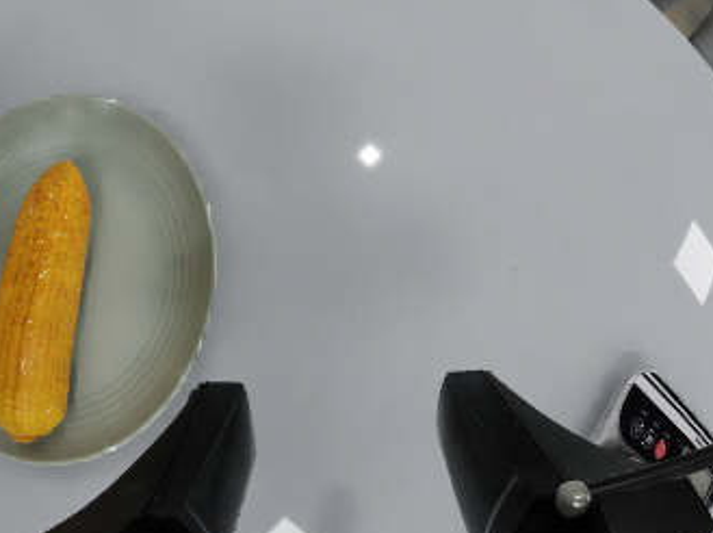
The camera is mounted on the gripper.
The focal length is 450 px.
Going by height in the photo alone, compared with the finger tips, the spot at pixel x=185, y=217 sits higher.
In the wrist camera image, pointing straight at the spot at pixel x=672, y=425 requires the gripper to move down.
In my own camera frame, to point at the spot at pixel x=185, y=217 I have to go up.
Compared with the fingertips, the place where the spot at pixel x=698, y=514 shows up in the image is lower.
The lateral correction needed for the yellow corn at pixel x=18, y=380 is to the left.
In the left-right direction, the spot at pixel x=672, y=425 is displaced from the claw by 21 cm to the right.
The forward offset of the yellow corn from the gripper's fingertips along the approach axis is 3 cm.
